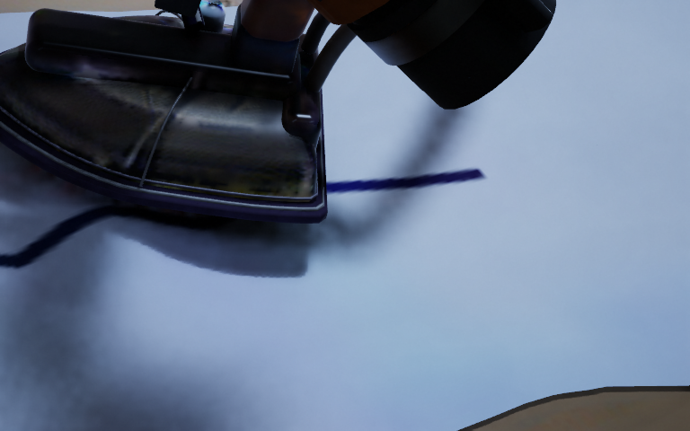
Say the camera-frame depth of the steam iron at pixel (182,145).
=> 123 centimeters
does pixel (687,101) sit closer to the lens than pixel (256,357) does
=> No
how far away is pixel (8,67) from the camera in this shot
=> 125 centimeters
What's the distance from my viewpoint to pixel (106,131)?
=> 123 centimeters
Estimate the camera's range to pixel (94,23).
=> 125 centimeters
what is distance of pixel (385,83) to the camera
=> 140 centimeters
